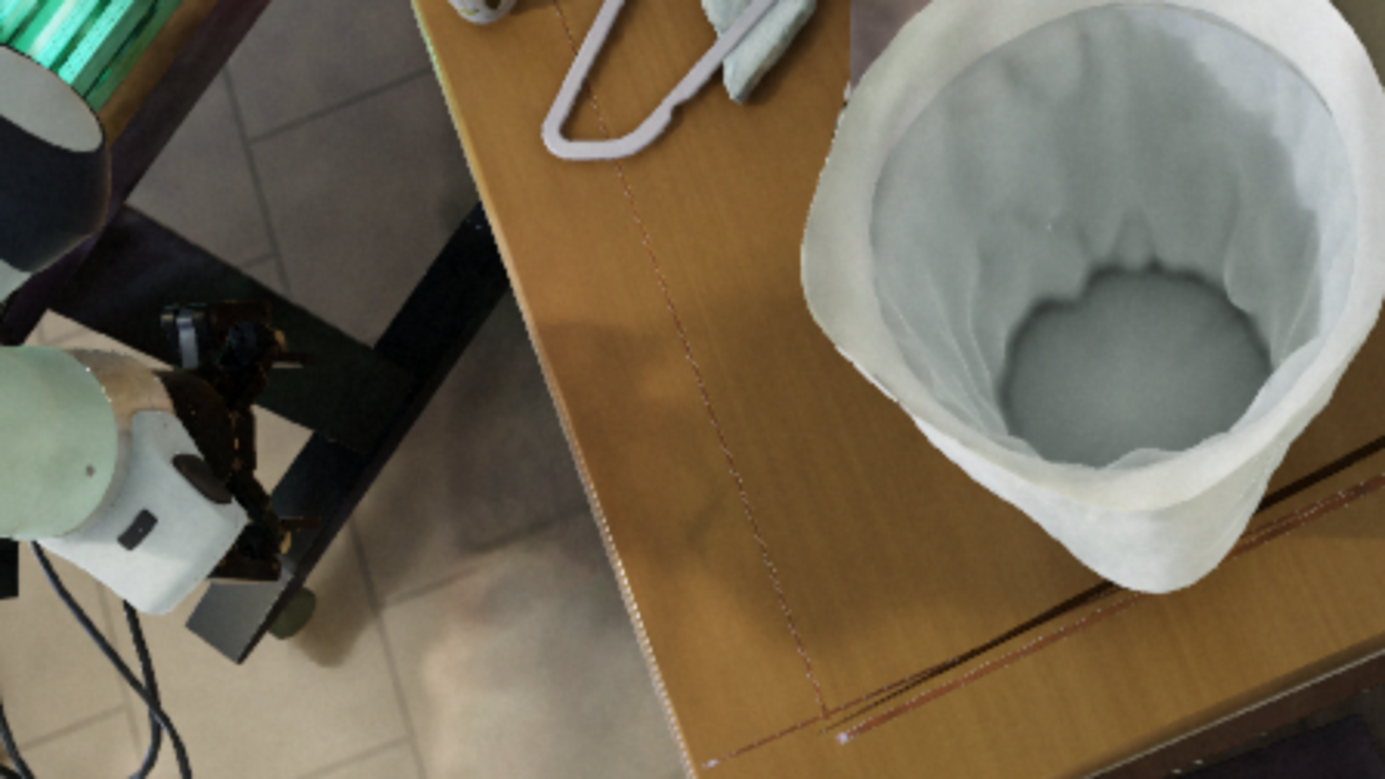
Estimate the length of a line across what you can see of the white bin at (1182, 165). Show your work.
Physical size ≈ 23.0 cm
Edges: (872, 63), (1344, 370)
Apparent size = √((1344 - 872)² + (370 - 63)²) = 563 px
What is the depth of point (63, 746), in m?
2.002
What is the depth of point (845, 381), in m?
1.074
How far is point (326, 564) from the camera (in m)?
2.014
